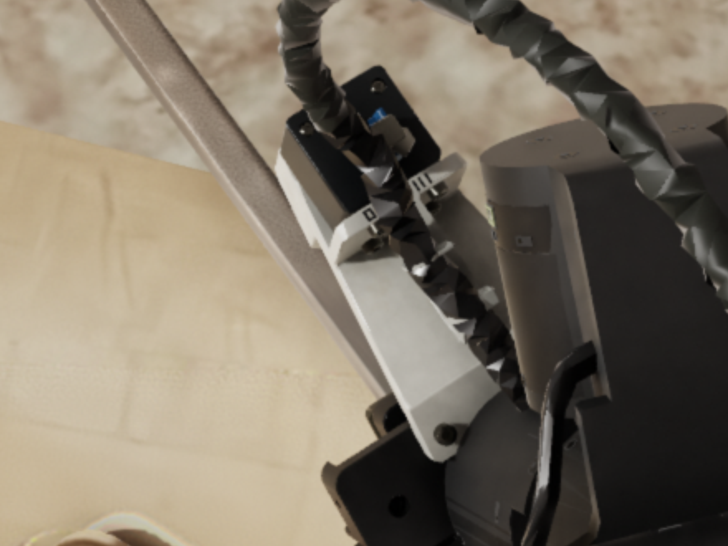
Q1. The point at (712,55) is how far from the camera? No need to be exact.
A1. 112cm

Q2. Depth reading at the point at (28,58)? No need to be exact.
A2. 113cm

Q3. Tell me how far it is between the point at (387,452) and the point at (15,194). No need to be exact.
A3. 23cm

